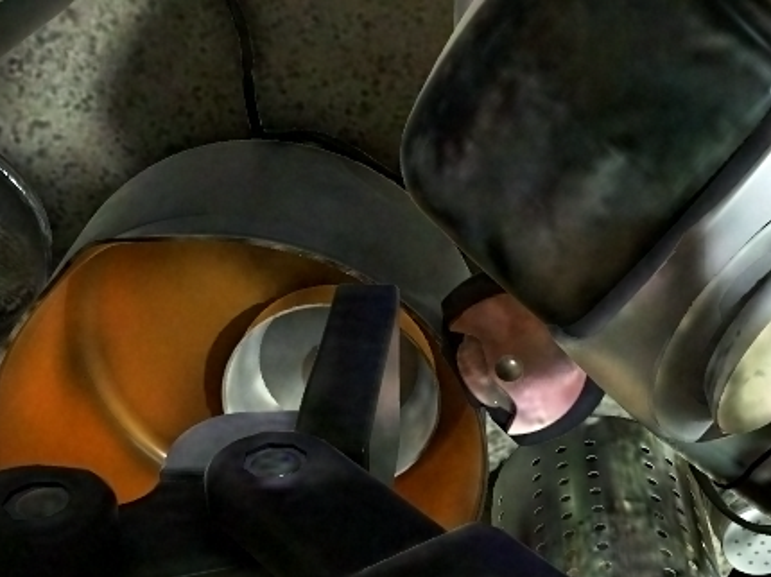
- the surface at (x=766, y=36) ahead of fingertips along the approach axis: 0.098 meters
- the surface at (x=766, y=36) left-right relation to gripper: Right
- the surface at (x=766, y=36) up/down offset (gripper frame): Up by 0.011 meters
